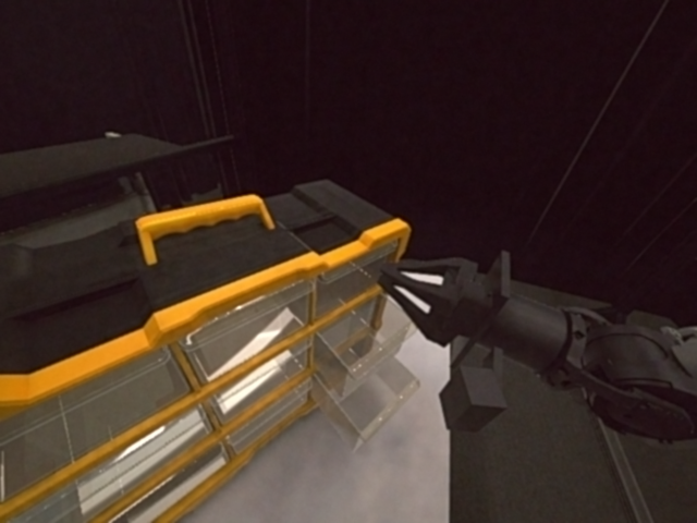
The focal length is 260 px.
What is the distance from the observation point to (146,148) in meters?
1.156

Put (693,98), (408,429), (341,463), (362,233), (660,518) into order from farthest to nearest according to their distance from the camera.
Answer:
(693,98), (660,518), (408,429), (341,463), (362,233)

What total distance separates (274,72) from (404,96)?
2.377 feet

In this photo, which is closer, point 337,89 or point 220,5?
point 220,5

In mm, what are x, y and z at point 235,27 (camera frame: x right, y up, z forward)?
(-558, 1157, 1263)

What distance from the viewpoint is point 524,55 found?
3.821 feet

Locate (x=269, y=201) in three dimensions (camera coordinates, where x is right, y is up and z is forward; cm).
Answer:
(-10.1, 7.7, 32.6)

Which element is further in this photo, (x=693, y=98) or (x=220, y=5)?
(x=693, y=98)

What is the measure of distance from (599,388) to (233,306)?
0.872 ft

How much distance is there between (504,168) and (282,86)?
133.7 cm

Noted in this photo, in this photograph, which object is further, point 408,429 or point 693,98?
point 693,98

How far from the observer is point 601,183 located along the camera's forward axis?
1.399 metres

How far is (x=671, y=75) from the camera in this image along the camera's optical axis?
3.602 feet

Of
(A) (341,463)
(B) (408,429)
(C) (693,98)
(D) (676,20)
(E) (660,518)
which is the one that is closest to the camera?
(A) (341,463)

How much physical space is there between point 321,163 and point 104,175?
101.7 centimetres

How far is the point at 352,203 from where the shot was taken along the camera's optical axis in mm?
329

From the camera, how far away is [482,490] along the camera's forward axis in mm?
878

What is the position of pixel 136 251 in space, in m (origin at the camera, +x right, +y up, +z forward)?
(-0.186, 0.009, 0.224)

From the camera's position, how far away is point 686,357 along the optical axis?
17.6 cm

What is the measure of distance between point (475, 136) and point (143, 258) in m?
1.625

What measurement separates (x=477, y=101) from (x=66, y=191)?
1.728 meters

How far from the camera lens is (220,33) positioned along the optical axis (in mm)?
1074

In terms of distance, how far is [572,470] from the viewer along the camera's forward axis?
37.62 inches
